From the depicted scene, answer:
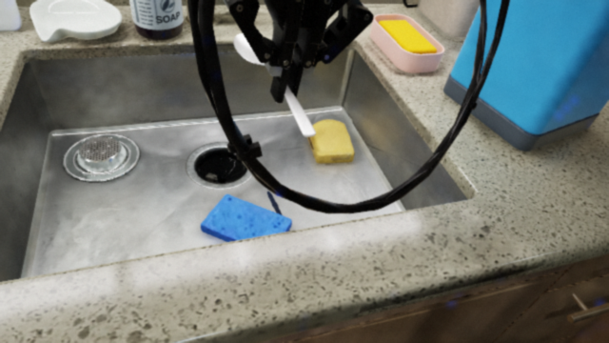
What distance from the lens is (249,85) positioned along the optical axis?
72.0 cm

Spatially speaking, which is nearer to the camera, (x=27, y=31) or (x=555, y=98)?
(x=555, y=98)

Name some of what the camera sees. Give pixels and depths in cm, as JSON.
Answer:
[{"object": "sink strainer", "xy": [108, 148], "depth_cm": 64.2}, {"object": "spoon", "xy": [291, 102], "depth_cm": 36.9}, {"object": "yellow sponge", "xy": [335, 132], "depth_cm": 73.6}, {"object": "pink soap dish", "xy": [414, 67], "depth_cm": 63.4}]

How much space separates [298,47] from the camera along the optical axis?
368mm

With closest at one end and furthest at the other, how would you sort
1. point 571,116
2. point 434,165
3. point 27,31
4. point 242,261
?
1. point 434,165
2. point 242,261
3. point 571,116
4. point 27,31

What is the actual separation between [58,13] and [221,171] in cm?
35.2

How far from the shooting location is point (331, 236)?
39.4 centimetres

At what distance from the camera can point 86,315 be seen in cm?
31.2

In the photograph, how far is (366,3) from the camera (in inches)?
32.72

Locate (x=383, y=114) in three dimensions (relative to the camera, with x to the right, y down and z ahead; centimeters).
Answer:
(12.9, -9.3, 66.4)

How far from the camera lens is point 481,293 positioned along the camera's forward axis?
1.658 feet

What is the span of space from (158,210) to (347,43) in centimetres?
38.8

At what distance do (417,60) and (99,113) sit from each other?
0.52m

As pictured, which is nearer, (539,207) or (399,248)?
(399,248)

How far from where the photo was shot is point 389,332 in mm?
504

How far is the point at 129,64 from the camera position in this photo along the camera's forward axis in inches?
24.77

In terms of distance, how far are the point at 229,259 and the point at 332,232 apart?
0.10 meters

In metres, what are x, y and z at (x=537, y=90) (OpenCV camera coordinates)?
(0.279, -0.096, 0.485)
